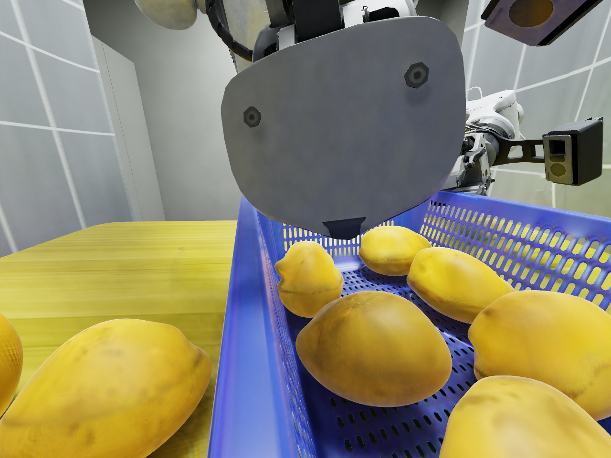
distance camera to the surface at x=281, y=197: 6.4 centimetres
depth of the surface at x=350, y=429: 13.3 centimetres
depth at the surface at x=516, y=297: 14.7 centimetres
